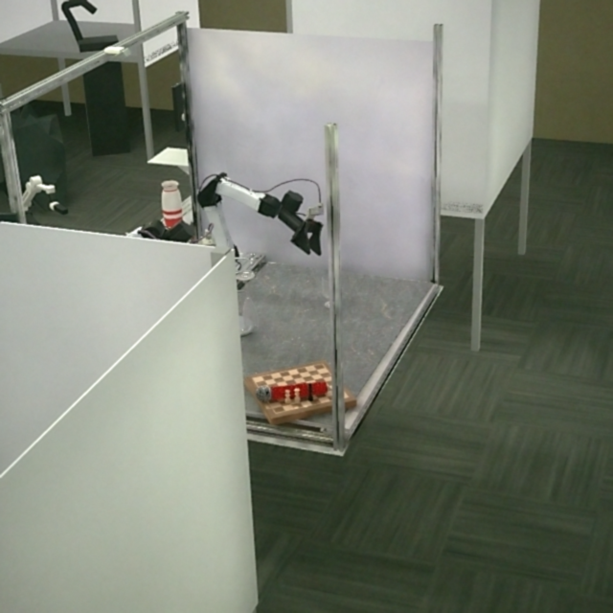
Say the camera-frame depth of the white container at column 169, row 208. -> Around 5.08 m
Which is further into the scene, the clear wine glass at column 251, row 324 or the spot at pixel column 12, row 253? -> The clear wine glass at column 251, row 324
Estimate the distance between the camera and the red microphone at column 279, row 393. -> Around 3.72 m
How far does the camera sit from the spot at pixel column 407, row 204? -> Around 4.52 m
